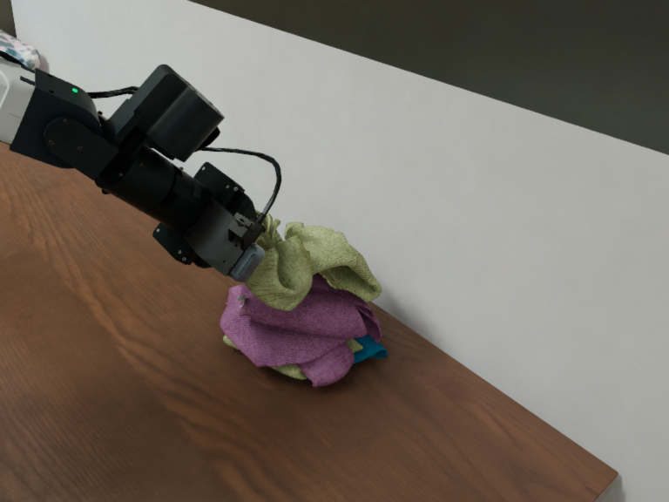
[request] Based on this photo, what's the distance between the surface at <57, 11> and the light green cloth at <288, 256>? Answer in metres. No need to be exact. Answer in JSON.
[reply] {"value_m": 1.27}
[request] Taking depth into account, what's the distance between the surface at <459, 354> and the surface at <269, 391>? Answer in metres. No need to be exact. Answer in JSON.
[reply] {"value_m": 0.26}
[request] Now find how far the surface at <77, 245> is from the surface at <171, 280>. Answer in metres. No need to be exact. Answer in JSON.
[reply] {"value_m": 0.19}
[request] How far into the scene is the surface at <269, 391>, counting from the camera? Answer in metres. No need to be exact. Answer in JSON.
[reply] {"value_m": 0.71}
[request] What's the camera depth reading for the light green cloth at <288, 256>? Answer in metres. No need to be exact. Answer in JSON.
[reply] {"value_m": 0.68}
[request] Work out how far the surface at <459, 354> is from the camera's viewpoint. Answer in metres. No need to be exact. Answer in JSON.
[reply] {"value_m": 0.79}
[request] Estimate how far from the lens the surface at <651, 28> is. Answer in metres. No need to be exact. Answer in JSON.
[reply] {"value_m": 0.52}
